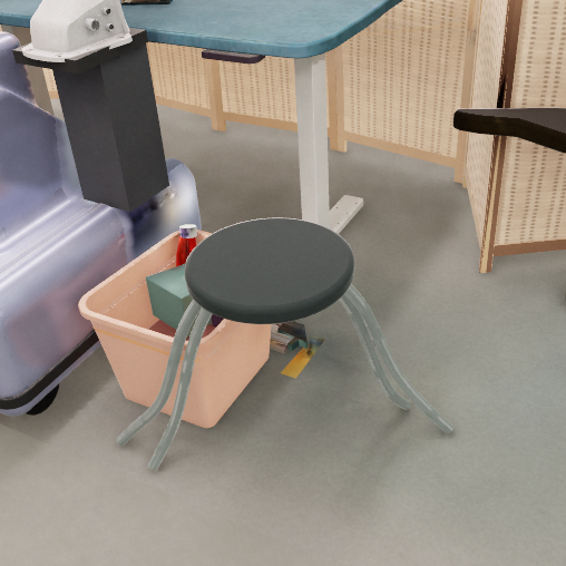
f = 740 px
How far from the camera would you say the surface at 186,413 is in metres? Number only.
=> 1.60
Is the surface at 411,67 more in the foreground than the surface at 23,366?
=> nope
Depth-wise, which is further back, the stool located at 251,267 or the surface at 442,76?
=> surface at 442,76
How much distance lies between the surface at 77,7 and the stool located at 251,267, point to point in metres? Number only.
=> 0.60
How far do you reckon the surface at 341,292 is from the surface at 442,76 in metres? Number only.
=> 1.30
Estimate the camera's range to the surface at 181,342. (in metres) Number only.
=> 1.37
Camera distance of the surface at 77,7 in metres? Number only.
=> 1.40
Report the depth value at the surface at 341,292. (in metres) Number only.
=> 1.24
